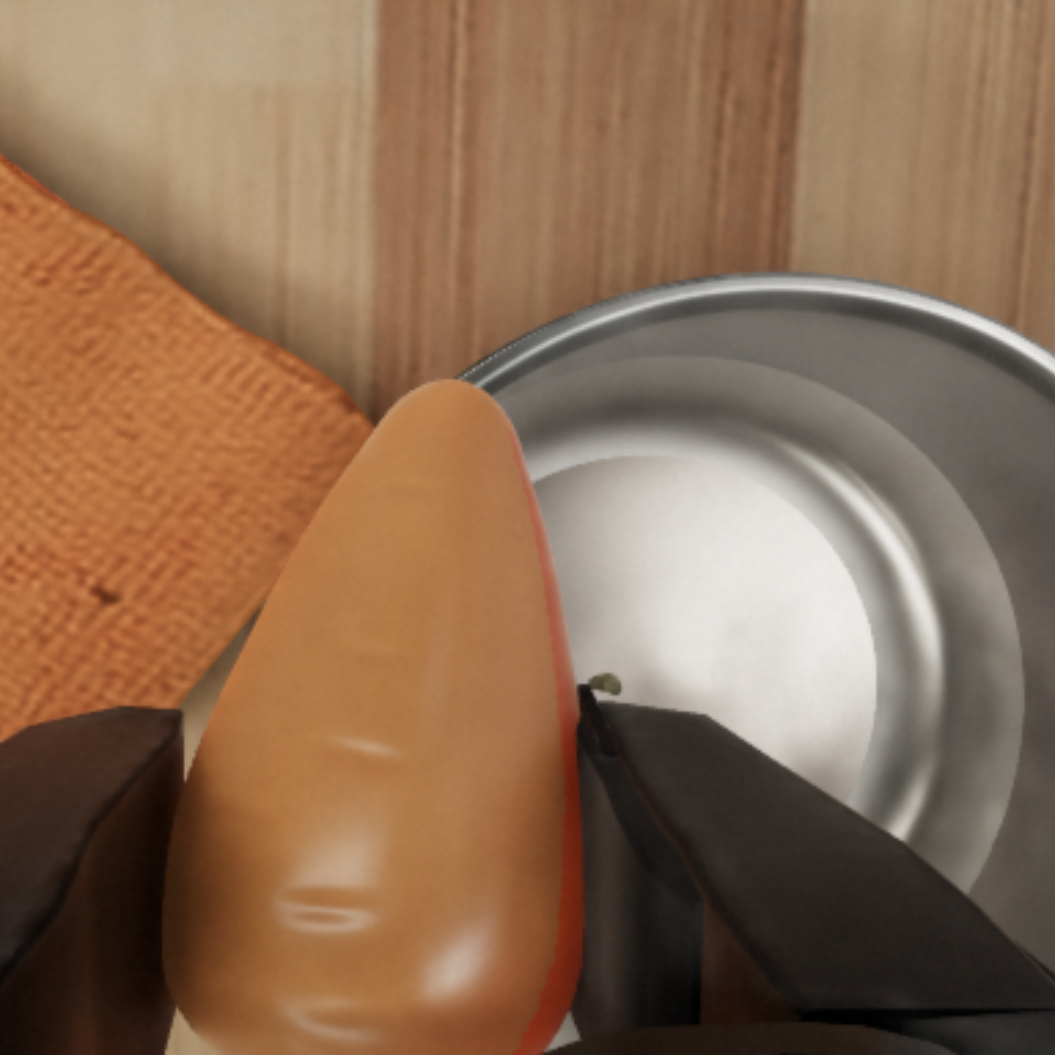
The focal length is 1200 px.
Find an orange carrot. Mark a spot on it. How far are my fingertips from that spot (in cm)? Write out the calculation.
Where the fingertips would meet: pixel (374, 832), depth ≈ 9.7 cm
Orange carrot: pixel (413, 597), depth ≈ 8.4 cm
Ahead = object depth - fingertip depth = 8.4 - 9.7 = -1.3 cm
Right of the fingertips ≈ 0.3 cm
Down from the fingertips ≈ -2.0 cm
Straight-line distance = sqrt(ahead^2 + right^2 + down^2) = sqrt((-1.3)^2 + 0.3^2 + (-2.0)^2) = 2.4 cm
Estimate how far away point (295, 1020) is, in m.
0.077
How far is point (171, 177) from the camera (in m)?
0.164
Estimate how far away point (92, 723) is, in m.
0.091
